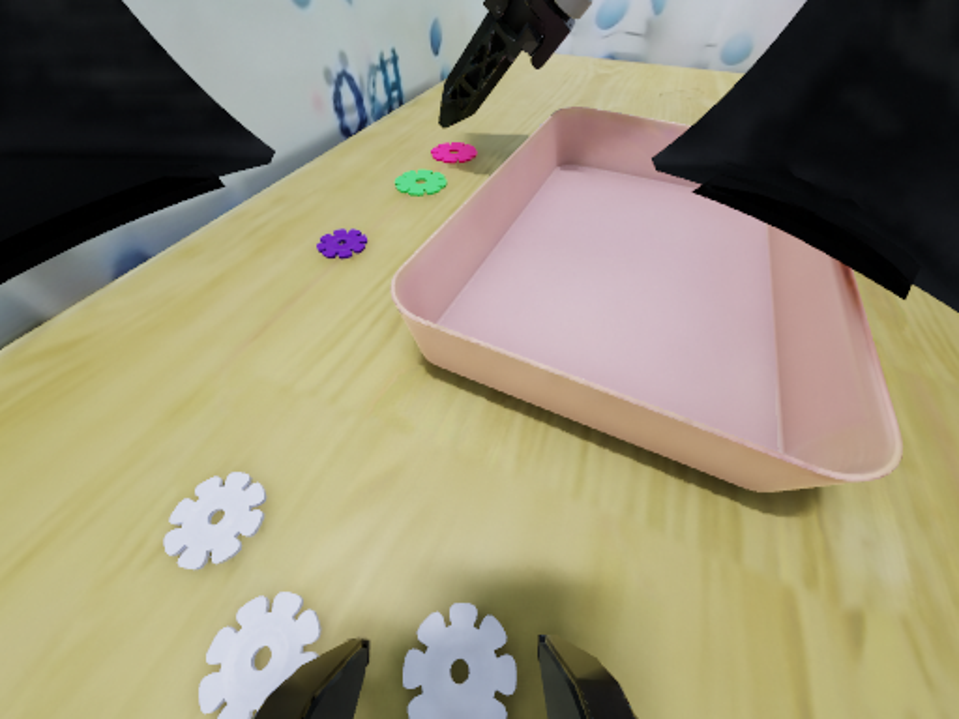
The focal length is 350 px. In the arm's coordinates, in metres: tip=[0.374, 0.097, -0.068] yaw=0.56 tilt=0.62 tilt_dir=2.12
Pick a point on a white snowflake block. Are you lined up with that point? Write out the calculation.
White snowflake block: at (437, 682)
Spot straight below the gripper: (461, 644)
Error right in the image ≈ -0.007 m
Error up in the image ≈ -0.007 m
Image right, in the arm's axes = (cos(yaw), sin(yaw)) = (cos(0.56), sin(0.56)) = (0.847, 0.531)
Image up, in the arm's axes = (-sin(yaw), cos(yaw)) = (-0.531, 0.847)
Move = error right · image right + error up · image up = -0.007 · (0.847, 0.531) + (-0.007) · (-0.531, 0.847) = (-0.002, -0.010) m
Goal = tip + move = (0.374, 0.097) + (-0.002, -0.010) = (0.372, 0.087) m
Length of the move = √((-0.002)² + (-0.010)²) = 0.010 m
Lined up (within 0.02 m)? 0.010 < 0.02, so yes
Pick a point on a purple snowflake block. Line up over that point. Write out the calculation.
Purple snowflake block: at (332, 246)
Spot straight below the gripper: (461, 644)
Error right in the image ≈ -0.090 m
Error up in the image ≈ 0.201 m
Image right, in the arm's axes = (cos(yaw), sin(yaw)) = (cos(0.56), sin(0.56)) = (0.847, 0.531)
Image up, in the arm's axes = (-sin(yaw), cos(yaw)) = (-0.531, 0.847)
Move = error right · image right + error up · image up = -0.090 · (0.847, 0.531) + 0.201 · (-0.531, 0.847) = (-0.183, 0.122) m
Goal = tip + move = (0.374, 0.097) + (-0.183, 0.122) = (0.191, 0.219) m
Length of the move = √((-0.183)² + 0.122²) = 0.220 m
Already lined up (within 0.02 m)? 0.220 ≥ 0.02, so no
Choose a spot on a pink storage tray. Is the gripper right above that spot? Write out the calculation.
Pink storage tray: at (566, 238)
Spot straight below the gripper: (461, 644)
Error right in the image ≈ 0.063 m
Error up in the image ≈ 0.210 m
Image right, in the arm's axes = (cos(yaw), sin(yaw)) = (cos(0.56), sin(0.56)) = (0.847, 0.531)
Image up, in the arm's axes = (-sin(yaw), cos(yaw)) = (-0.531, 0.847)
Move = error right · image right + error up · image up = 0.063 · (0.847, 0.531) + 0.210 · (-0.531, 0.847) = (-0.058, 0.211) m
Goal = tip + move = (0.374, 0.097) + (-0.058, 0.211) = (0.316, 0.308) m
Length of the move = √((-0.058)² + 0.211²) = 0.219 m
Lined up (within 0.02 m)? 0.219 ≥ 0.02, so no
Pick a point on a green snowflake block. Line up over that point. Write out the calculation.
Green snowflake block: at (437, 178)
Spot straight below the gripper: (461, 644)
Error right in the image ≈ -0.029 m
Error up in the image ≈ 0.294 m
Image right, in the arm's axes = (cos(yaw), sin(yaw)) = (cos(0.56), sin(0.56)) = (0.847, 0.531)
Image up, in the arm's axes = (-sin(yaw), cos(yaw)) = (-0.531, 0.847)
Move = error right · image right + error up · image up = -0.029 · (0.847, 0.531) + 0.294 · (-0.531, 0.847) = (-0.181, 0.234) m
Goal = tip + move = (0.374, 0.097) + (-0.181, 0.234) = (0.193, 0.331) m
Length of the move = √((-0.181)² + 0.234²) = 0.296 m
Already lined up (within 0.02 m)? 0.296 ≥ 0.02, so no
